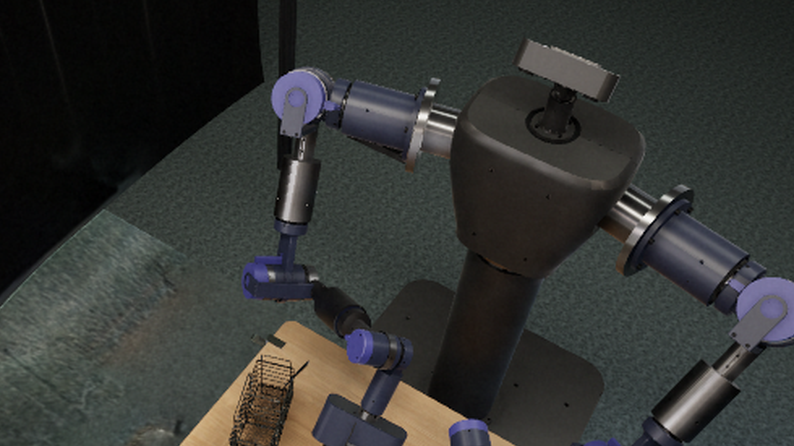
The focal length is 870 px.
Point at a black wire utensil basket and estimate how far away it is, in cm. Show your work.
Pixel: (234, 433)
Edges: (236, 408), (284, 423)
Size in pixels = √((284 - 236)² + (423 - 408)²) = 50 px
True size ≈ 10.6 cm
Depth = focal length · true size / size in pixels = 870 · 10.6 / 50 = 184.4 cm
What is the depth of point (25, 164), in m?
2.617
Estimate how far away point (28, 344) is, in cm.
267.4
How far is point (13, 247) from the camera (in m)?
2.735
